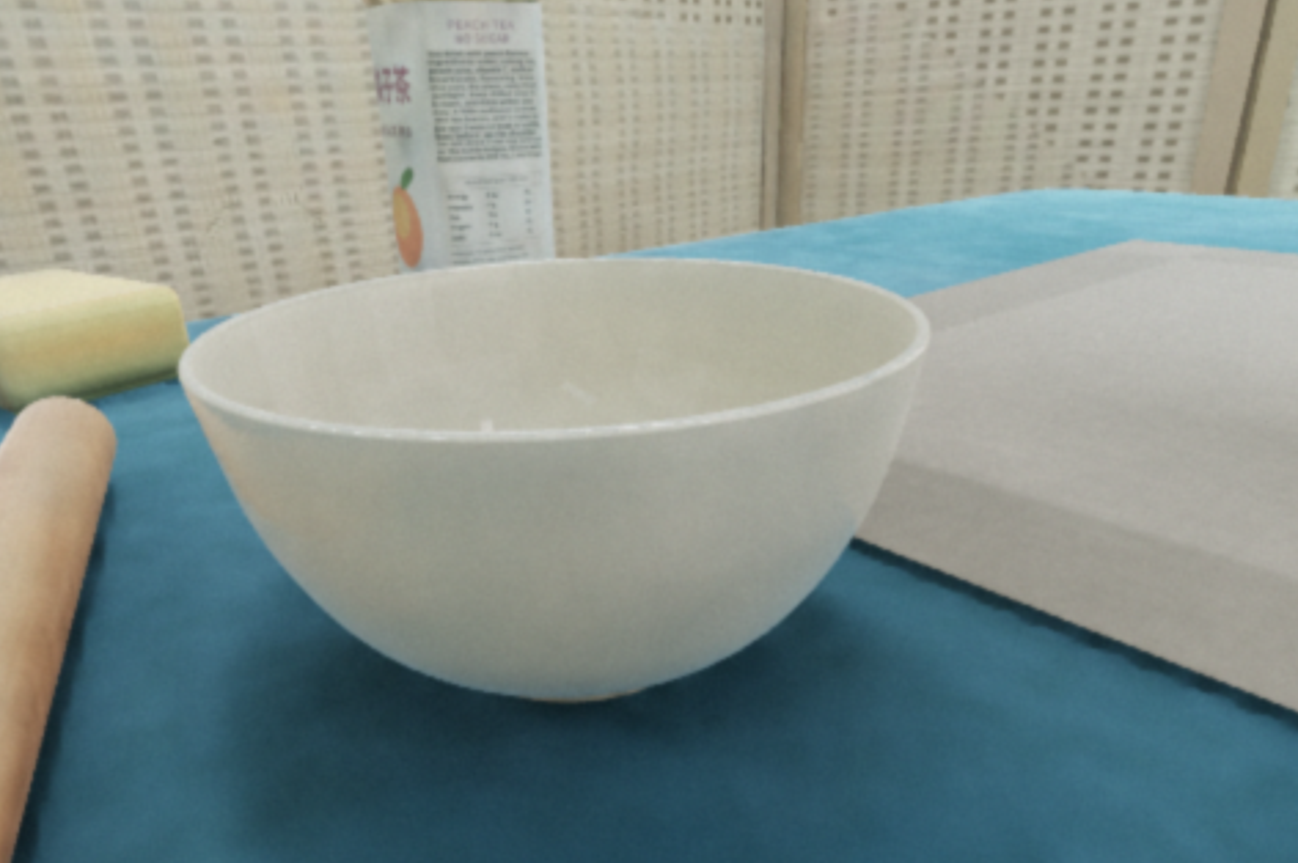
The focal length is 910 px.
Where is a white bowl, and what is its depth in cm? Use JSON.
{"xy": [556, 399], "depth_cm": 21.0}
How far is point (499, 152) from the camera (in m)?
0.364
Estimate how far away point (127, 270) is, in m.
0.681
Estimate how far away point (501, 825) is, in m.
0.133
